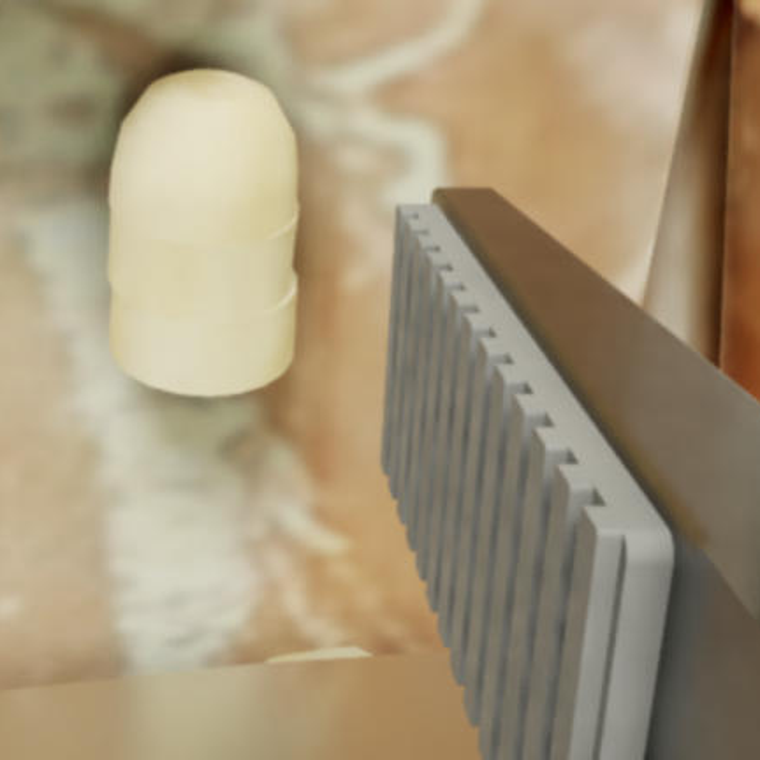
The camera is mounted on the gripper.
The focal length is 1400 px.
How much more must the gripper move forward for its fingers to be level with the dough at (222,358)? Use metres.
0.069m

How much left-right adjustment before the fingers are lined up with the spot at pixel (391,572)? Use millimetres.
right: 40mm

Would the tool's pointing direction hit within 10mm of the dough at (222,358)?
nope

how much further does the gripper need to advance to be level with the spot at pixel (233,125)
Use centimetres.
6.7cm

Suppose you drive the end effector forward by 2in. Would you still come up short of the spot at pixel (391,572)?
yep

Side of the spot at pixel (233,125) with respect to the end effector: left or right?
right

